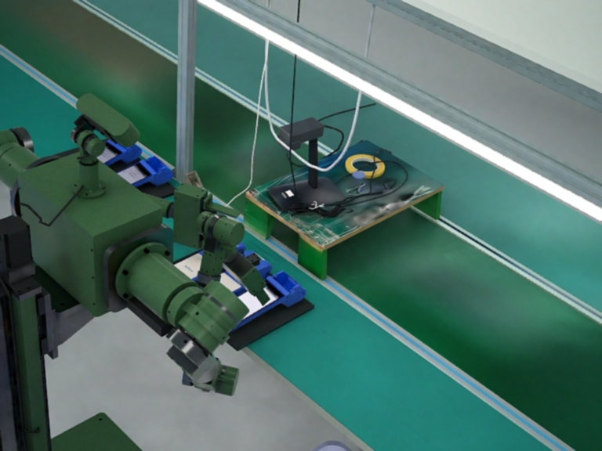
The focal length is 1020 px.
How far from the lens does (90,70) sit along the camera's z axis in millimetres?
3442

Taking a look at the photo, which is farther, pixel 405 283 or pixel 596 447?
pixel 405 283

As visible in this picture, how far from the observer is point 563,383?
237.3 centimetres

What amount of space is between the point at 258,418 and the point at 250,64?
1.226 metres

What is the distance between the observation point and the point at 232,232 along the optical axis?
2142 millimetres

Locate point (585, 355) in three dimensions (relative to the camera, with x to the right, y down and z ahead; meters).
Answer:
(0.685, 0.315, 2.459)

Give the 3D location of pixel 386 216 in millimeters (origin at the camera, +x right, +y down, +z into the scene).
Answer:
(226, -24, 2684)

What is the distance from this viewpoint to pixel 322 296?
2552 millimetres

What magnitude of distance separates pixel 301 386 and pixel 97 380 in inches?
46.72

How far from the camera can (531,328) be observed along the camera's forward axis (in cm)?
252.6

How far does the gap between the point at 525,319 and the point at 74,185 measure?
1.183 metres

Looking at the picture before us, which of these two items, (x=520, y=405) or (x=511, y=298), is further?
(x=511, y=298)

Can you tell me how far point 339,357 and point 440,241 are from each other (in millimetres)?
577

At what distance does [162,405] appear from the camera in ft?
10.497

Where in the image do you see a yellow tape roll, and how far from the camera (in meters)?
[371,158], 2.885 meters

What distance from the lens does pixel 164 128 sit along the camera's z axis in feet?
10.400

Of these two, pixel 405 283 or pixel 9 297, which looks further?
pixel 405 283

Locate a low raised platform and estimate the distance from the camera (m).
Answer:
(418, 185), 2.807 m

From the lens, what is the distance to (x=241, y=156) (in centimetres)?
307.3
